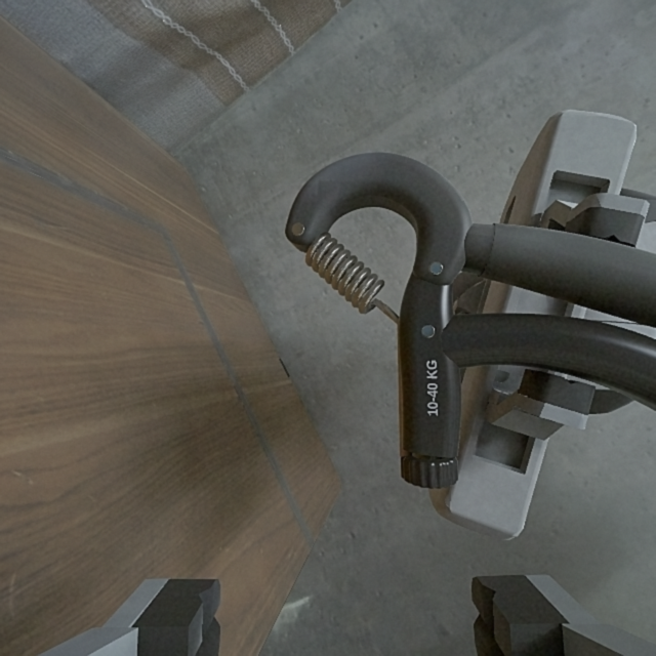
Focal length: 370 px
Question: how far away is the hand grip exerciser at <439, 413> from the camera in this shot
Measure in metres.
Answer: 0.121

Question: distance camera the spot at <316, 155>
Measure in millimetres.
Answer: 758

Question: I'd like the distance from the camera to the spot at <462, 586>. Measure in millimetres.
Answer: 639

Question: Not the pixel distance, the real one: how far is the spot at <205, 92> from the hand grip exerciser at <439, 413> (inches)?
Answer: 31.4

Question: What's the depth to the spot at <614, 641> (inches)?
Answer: 2.2

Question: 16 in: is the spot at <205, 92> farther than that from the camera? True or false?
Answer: true

